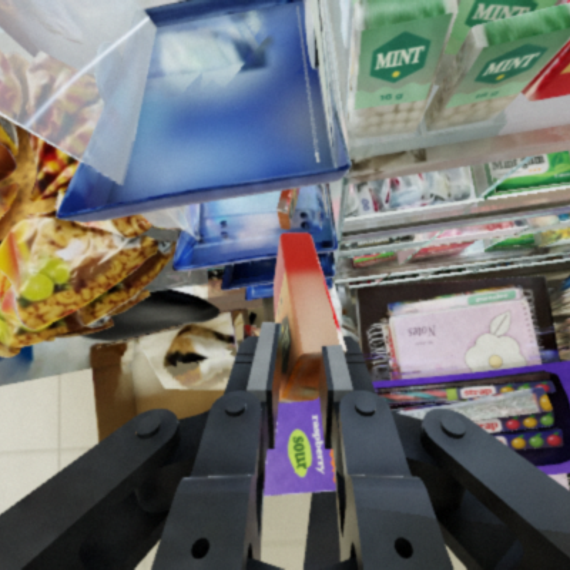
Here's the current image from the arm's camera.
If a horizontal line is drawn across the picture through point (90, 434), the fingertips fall above it.
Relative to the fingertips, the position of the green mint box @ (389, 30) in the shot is higher.
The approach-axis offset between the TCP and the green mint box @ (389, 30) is 55 millimetres.
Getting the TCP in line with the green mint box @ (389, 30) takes 35 millimetres to the right and 110 millimetres up.
